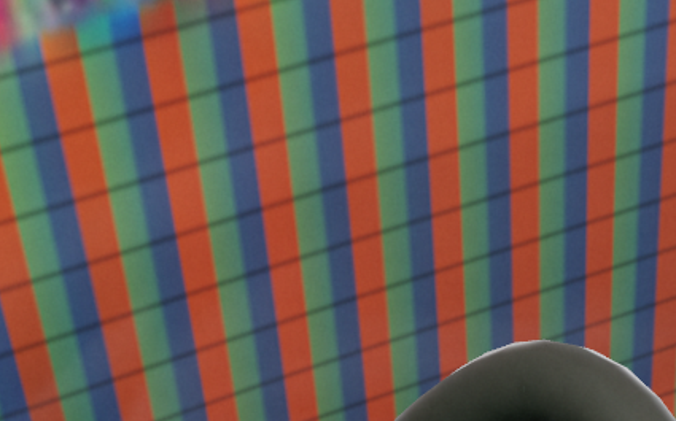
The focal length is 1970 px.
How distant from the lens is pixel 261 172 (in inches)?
32.81

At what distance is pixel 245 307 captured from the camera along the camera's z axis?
878 millimetres

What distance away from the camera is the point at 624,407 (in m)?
0.208

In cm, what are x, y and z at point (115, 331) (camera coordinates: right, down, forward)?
(-9.7, 5.2, 85.6)

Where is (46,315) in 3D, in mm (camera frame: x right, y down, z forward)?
(-123, 44, 836)

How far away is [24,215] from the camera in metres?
0.800

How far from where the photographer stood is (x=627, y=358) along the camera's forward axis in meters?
1.002

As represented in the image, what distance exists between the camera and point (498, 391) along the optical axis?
22.1cm

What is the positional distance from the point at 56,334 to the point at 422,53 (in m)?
0.197

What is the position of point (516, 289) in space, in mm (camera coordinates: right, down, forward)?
(85, 38, 939)

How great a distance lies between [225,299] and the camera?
0.870 m

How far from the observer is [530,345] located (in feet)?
0.729

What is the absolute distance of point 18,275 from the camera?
81.8 cm
